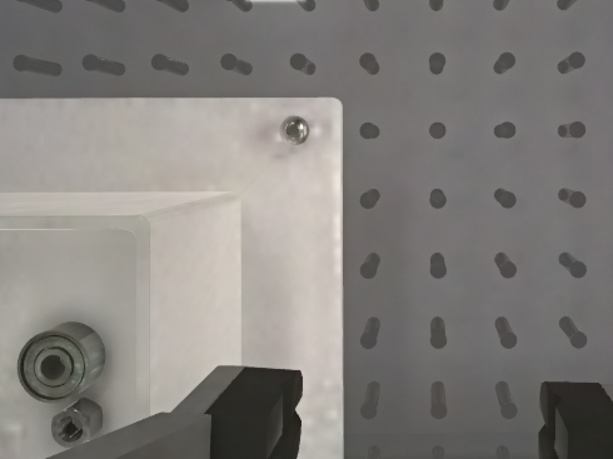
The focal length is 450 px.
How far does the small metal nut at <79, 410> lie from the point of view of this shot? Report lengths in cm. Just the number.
19.1

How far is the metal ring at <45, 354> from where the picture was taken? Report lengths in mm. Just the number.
188

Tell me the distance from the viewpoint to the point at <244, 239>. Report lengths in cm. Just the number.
17.2

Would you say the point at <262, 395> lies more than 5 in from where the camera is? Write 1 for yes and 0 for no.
0

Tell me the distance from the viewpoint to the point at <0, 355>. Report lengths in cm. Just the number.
20.3

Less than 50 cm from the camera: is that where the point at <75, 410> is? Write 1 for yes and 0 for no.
1

